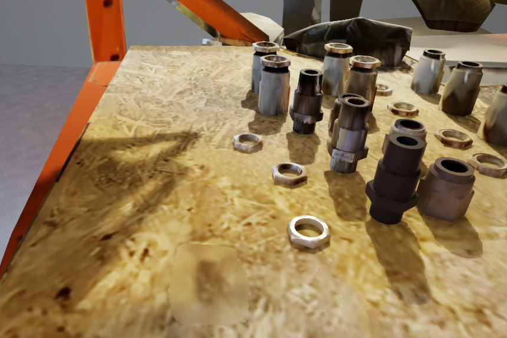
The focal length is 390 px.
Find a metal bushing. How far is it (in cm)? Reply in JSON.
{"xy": [356, 131], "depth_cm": 25.1}
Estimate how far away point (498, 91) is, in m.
0.311
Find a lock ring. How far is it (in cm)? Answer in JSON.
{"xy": [352, 60], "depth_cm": 34.7}
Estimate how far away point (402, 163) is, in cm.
20.4
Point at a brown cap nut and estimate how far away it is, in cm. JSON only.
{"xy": [452, 193], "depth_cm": 22.1}
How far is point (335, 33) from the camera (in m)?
0.505
